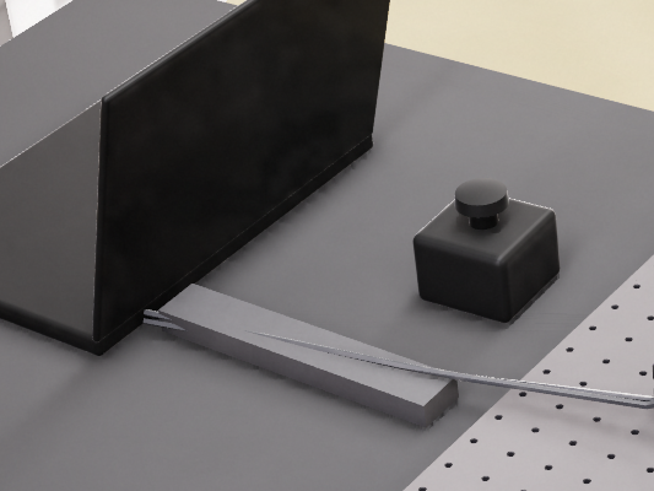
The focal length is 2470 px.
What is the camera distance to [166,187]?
178.7 cm

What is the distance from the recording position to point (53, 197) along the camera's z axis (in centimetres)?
199.7

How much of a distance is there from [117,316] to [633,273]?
0.385m

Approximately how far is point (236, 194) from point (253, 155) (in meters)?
0.033

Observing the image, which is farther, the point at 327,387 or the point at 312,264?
the point at 312,264

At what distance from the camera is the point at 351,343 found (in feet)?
5.789

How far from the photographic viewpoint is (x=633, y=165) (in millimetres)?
1967

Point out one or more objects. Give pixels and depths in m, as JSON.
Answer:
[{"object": "black box", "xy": [482, 255], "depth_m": 1.776}, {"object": "laptop", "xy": [211, 130], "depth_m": 1.802}]

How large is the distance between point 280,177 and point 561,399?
344 mm

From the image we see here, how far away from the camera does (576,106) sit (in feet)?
6.747

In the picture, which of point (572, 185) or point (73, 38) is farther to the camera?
point (73, 38)

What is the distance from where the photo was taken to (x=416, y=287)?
1.855m

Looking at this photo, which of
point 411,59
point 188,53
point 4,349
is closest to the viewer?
point 188,53

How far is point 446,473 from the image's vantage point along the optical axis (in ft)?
5.386

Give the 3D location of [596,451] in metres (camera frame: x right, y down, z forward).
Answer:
(0.180, 0.137, 1.643)

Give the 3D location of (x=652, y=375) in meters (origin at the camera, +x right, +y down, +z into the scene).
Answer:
(0.225, 0.089, 1.707)

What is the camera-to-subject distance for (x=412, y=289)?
185.4cm

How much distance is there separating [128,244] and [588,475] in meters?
0.385
